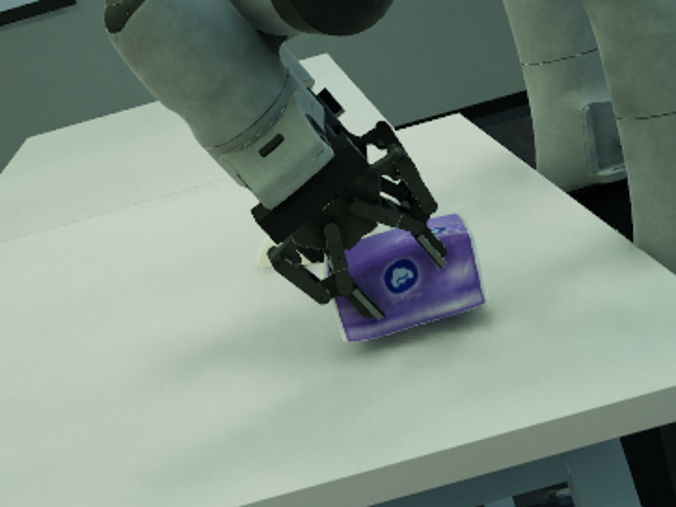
**Question:** the depth at the spot at pixel (388, 127)?
**Answer:** around 1.51 m

**Question:** The spot at pixel (393, 282) is less than 2.2 m from camera, true? Answer yes or no.
**Answer:** yes

**Question:** For this image, determine the depth of the spot at pixel (302, 25).
**Answer:** around 1.23 m

**Question:** What's the depth of the spot at pixel (144, 51) in this frame?
**Answer:** around 1.24 m

**Question:** Distance of the spot at pixel (166, 60) from the lens?
**Answer:** around 1.24 m

**Question:** Please report the distance between the lens and the spot at pixel (291, 64).
**Answer:** around 1.51 m

